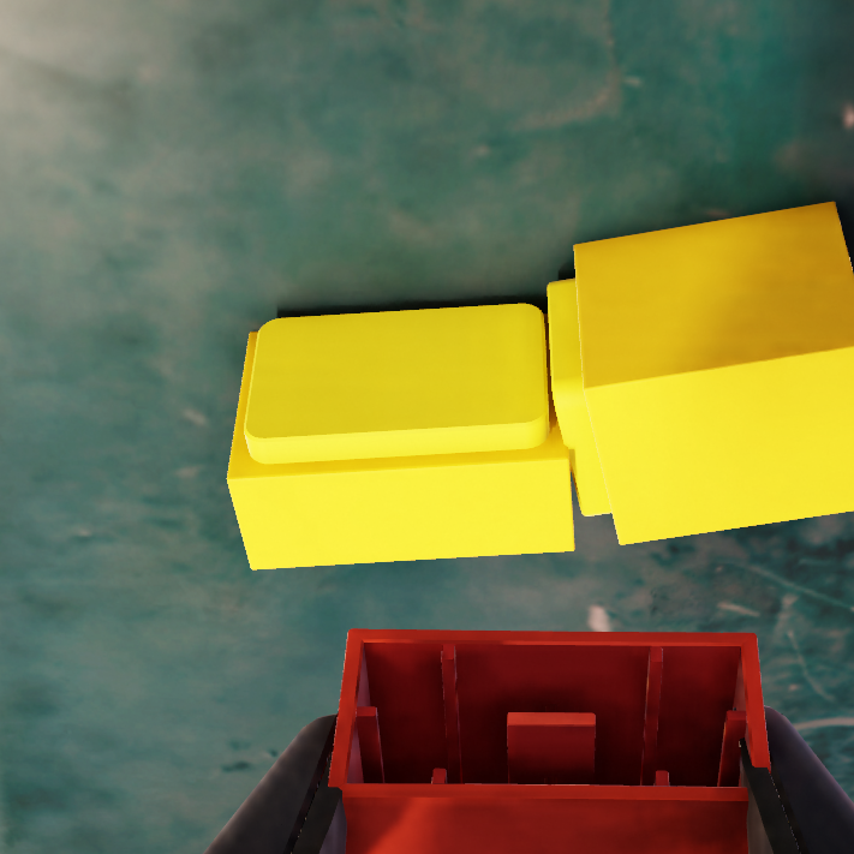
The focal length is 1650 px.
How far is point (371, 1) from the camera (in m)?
0.213
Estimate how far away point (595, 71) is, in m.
0.222
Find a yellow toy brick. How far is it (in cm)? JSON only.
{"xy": [308, 437], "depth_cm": 22.7}
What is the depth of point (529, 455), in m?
0.229
